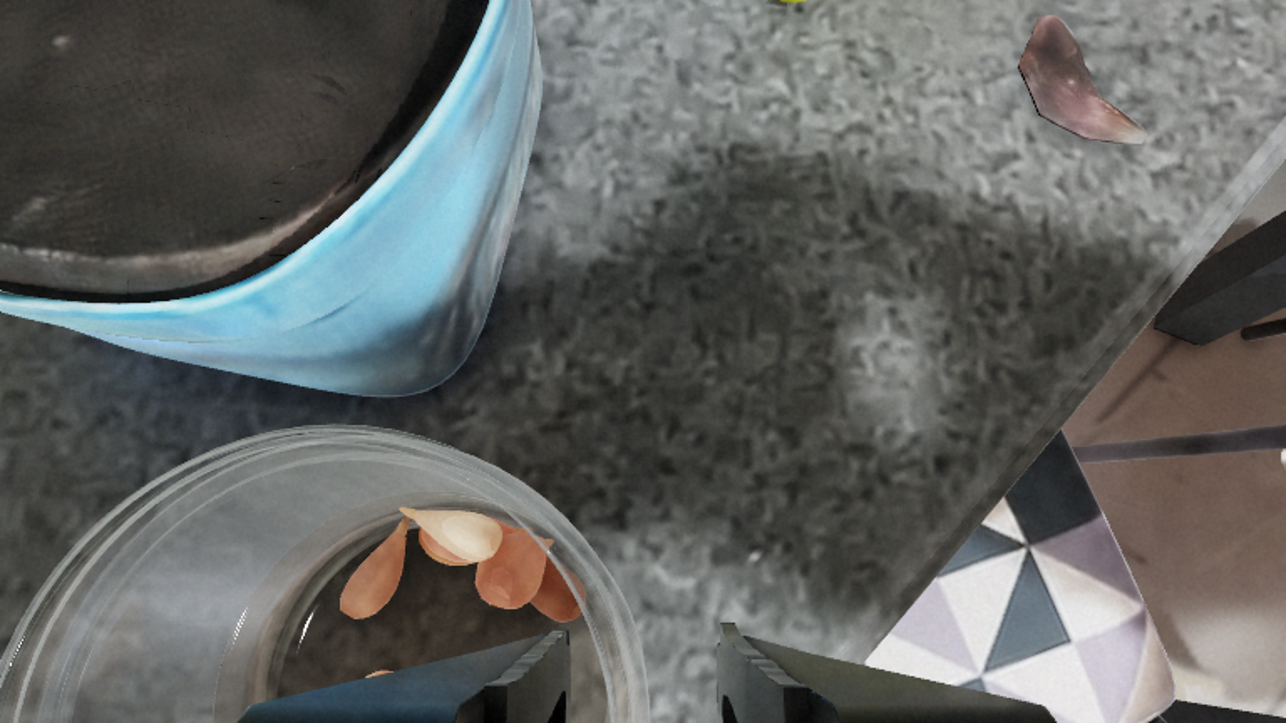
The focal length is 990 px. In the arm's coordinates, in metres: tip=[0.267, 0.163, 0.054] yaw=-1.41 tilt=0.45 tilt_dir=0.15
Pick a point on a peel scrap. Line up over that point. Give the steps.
Peel scrap: pixel (1070, 111)
Spot straight below the gripper: (641, 645)
Error right in the picture ≈ 0.132 m
Error up in the picture ≈ 0.156 m
Picture right, in the arm's axes = (cos(yaw), sin(yaw)) = (cos(-1.41), sin(-1.41)) = (0.160, -0.987)
Picture up, in the arm's axes = (-sin(yaw), cos(yaw)) = (0.987, 0.160)
Move = error right × picture right + error up × picture up = 0.132 × (0.160, -0.987) + 0.156 × (0.987, 0.160) = (0.175, -0.105) m
New position = tip + move = (0.267, 0.163) + (0.175, -0.105) = (0.442, 0.058) m
Distance to move = √(0.175² + (-0.105)²) = 0.204 m
Already lined up (within 0.02 m)? 0.204 ≥ 0.02, so no
